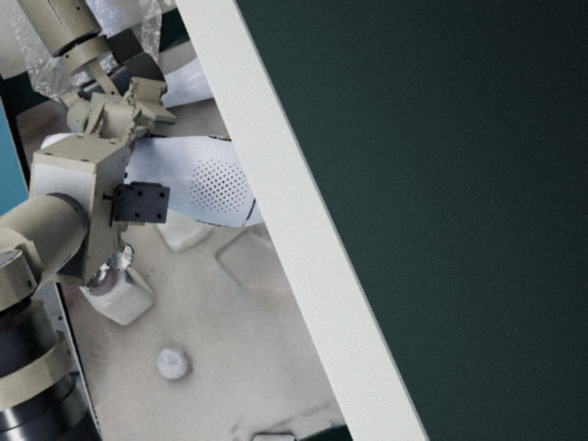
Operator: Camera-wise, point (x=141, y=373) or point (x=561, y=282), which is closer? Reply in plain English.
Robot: Closer: point (x=561, y=282)
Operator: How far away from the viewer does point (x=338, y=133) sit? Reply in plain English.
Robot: I'd estimate 0.529 meters.
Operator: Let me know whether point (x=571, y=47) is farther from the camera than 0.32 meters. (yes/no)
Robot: Yes
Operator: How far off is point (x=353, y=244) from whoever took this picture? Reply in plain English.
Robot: Depth: 0.502 meters.
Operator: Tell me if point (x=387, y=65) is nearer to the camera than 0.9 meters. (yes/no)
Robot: Yes
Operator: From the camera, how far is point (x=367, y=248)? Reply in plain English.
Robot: About 0.500 meters from the camera.
